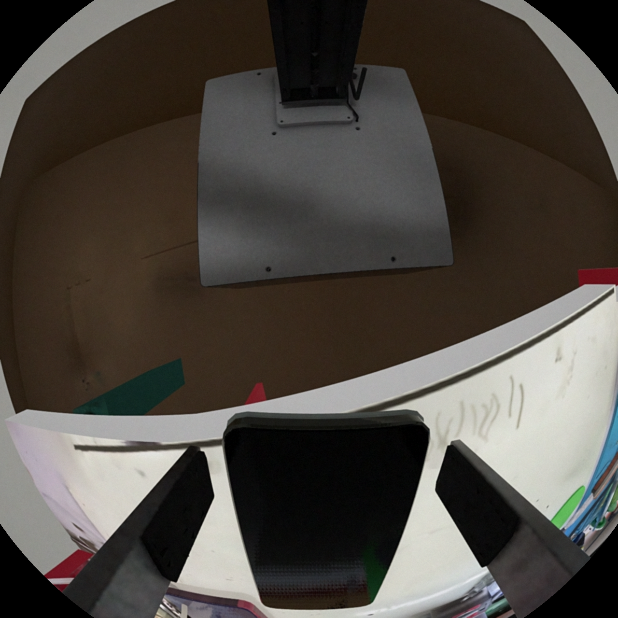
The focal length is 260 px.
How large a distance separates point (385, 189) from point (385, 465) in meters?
0.527

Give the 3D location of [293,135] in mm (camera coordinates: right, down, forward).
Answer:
(-34, -378, 479)

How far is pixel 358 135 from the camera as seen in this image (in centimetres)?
47.9

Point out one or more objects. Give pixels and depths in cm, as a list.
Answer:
- black smartphone (332, 529): 8.1 cm

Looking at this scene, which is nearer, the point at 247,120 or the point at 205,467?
the point at 205,467

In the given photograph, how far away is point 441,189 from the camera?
0.486 m

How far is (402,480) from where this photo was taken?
79 mm

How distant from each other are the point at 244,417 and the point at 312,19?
19.56 inches

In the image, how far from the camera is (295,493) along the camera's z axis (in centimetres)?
7.9

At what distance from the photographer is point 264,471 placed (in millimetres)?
78

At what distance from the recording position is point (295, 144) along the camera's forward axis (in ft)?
1.576

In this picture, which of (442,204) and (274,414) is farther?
(442,204)

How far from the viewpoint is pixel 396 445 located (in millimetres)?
78

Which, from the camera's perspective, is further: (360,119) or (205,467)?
(360,119)

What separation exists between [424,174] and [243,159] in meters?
0.399

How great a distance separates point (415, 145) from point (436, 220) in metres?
0.189

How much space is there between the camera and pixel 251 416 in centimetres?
8.5

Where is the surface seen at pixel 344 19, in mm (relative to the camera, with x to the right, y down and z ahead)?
(57, -472, 227)
